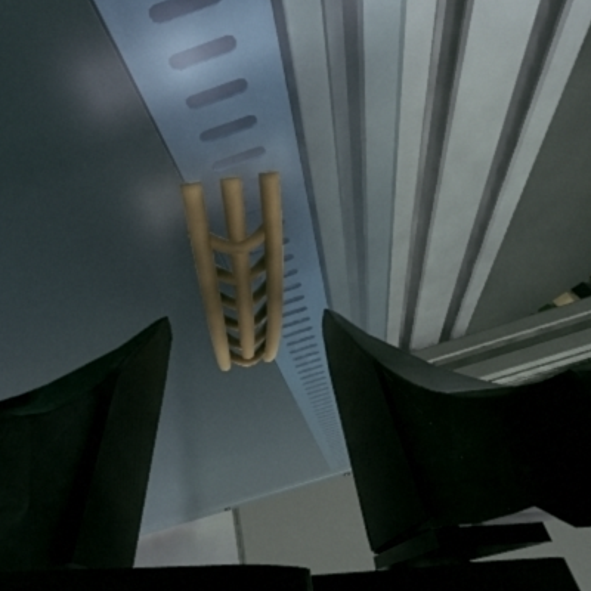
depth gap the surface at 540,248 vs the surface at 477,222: 159 cm
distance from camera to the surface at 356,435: 12 cm
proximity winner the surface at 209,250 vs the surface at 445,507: the surface at 445,507
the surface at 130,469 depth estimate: 10 cm
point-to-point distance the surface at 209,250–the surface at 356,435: 7 cm
